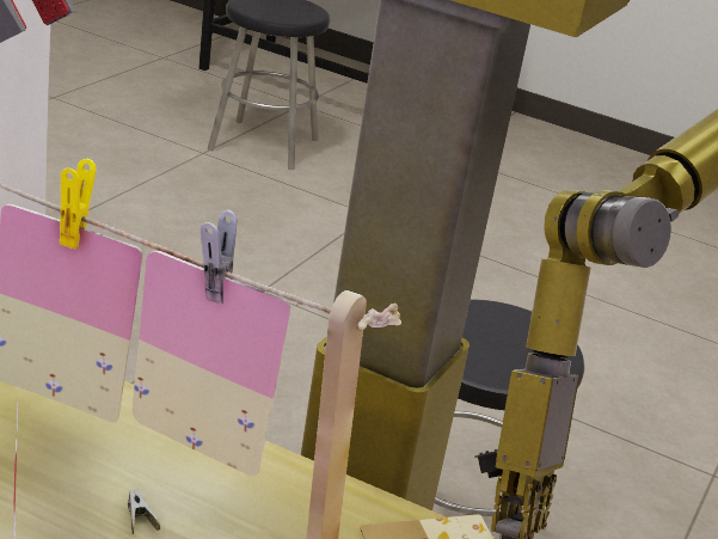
Operator: farther from camera: point column 480, row 427 or the yellow clothes clip @ column 68, row 230?
Robot: point column 480, row 427
Operator: Camera distance of the grey clip @ column 213, row 263 (cm)?
Robot: 70.7
Operator: Find which of point column 600, row 343 and point column 122, row 514 lies farther from the camera.
Robot: point column 600, row 343
Operator: In three-dimensional space, how far apart are the yellow clothes clip @ column 68, row 230 and the grey clip @ column 213, row 263 (cm)?
Robot: 10.3
